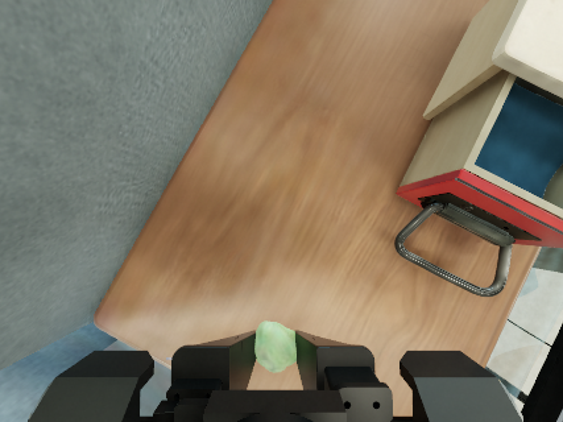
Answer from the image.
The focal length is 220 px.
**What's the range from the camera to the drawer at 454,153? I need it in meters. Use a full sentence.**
The distance from the camera to the drawer at 454,153 is 0.177m.

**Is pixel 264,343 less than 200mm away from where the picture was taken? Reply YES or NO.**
YES

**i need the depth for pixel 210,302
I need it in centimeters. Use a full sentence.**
Pixel 210,302 lies at roughly 23.8cm from the camera.

